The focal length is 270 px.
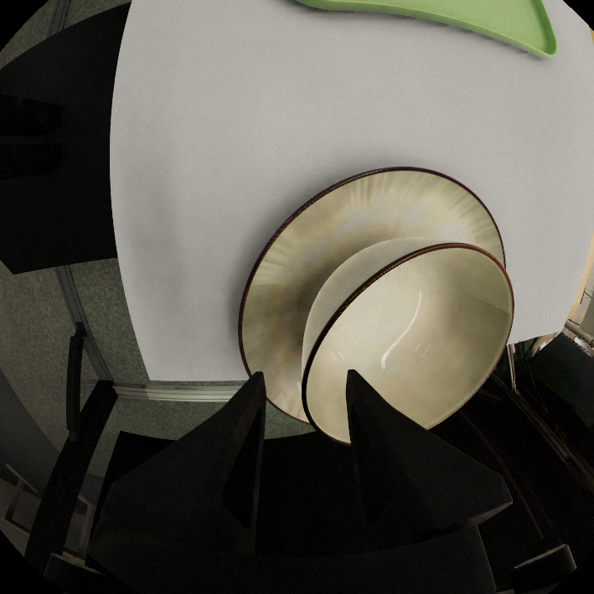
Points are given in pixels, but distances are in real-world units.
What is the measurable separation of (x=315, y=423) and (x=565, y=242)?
0.318 meters

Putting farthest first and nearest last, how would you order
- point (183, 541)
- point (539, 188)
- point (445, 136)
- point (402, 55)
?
point (539, 188) → point (445, 136) → point (402, 55) → point (183, 541)

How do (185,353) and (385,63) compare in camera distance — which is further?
(185,353)

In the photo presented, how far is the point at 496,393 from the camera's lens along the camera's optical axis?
100.1 centimetres

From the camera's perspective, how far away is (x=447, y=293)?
0.147m

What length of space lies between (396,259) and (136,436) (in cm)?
155.5

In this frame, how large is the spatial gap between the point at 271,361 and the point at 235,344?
0.104ft

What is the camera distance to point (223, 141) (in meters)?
0.120

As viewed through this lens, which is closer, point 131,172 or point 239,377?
point 131,172

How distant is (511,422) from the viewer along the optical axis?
1024 mm

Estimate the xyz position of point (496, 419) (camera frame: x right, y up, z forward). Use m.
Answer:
(1.127, -0.709, 1.112)

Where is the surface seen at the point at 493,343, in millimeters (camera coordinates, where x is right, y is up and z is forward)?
(112, -27, 122)

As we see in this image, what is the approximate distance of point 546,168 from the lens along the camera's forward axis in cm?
14.5

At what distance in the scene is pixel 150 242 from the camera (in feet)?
0.449

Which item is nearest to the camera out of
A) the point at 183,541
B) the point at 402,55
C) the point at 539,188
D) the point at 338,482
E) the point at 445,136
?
the point at 183,541

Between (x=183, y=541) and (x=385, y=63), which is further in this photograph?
(x=385, y=63)

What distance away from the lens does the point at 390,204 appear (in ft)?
0.429

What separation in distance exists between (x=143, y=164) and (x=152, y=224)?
3.5 cm

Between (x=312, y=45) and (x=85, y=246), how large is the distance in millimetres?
611

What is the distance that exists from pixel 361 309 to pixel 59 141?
27.12 inches

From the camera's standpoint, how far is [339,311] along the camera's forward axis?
3.40 inches

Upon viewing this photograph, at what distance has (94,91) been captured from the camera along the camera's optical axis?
1.054 feet

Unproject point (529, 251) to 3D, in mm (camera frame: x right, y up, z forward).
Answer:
(215, 41, 180)
